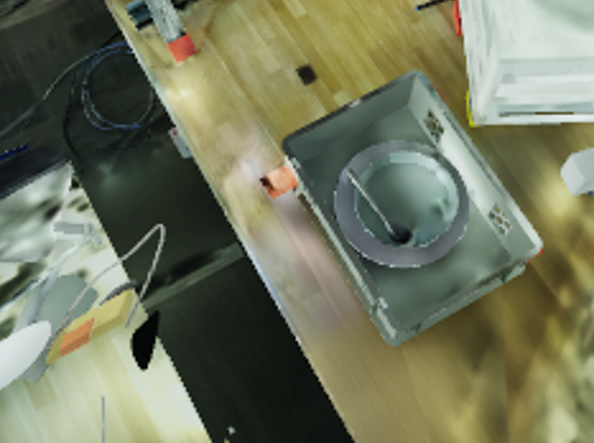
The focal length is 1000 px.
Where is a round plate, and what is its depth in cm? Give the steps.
Location: (401, 255)
Endpoints: (334, 203), (468, 203)
Size in pixels = 468 − 334 = 134 px
Actual size ≈ 24.3 cm
Distance from the camera = focal length × actual size / size in pixels = 1000 × 24.3 / 134 = 181.3 cm
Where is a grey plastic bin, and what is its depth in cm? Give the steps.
Location: (462, 268)
Endpoints: (349, 104), (470, 302)
Size in pixels = √((470 − 349)² + (302 − 104)²) = 232 px
Actual size ≈ 41.2 cm
Distance from the camera = focal length × actual size / size in pixels = 1000 × 41.2 / 232 = 177.6 cm
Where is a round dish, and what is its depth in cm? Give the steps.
Location: (409, 189)
Endpoints: (354, 201), (458, 201)
Size in pixels = 458 − 354 = 104 px
Actual size ≈ 18.8 cm
Distance from the camera = focal length × actual size / size in pixels = 1000 × 18.8 / 104 = 180.8 cm
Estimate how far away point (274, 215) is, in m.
1.835
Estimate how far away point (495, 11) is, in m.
1.652
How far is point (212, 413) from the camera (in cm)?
242.9
